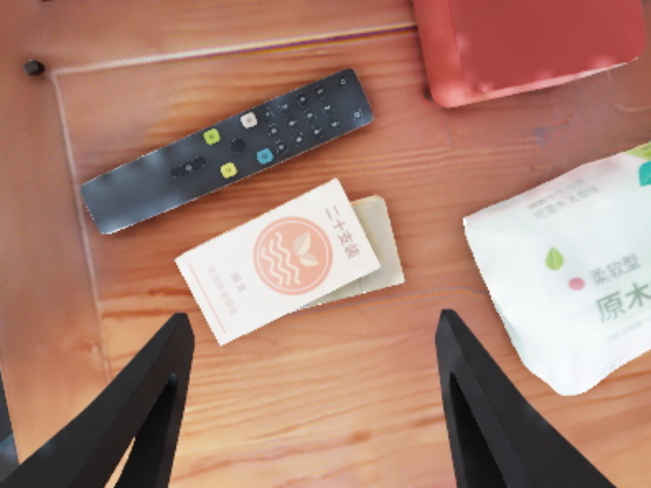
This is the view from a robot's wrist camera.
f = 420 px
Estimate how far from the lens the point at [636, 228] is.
About 20.3 cm
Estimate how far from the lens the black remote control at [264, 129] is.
About 24.4 cm
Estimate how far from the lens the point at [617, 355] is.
About 21.9 cm
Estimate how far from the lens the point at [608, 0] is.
About 18.8 cm
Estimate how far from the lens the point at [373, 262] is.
About 23.9 cm
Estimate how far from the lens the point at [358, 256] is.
About 23.8 cm
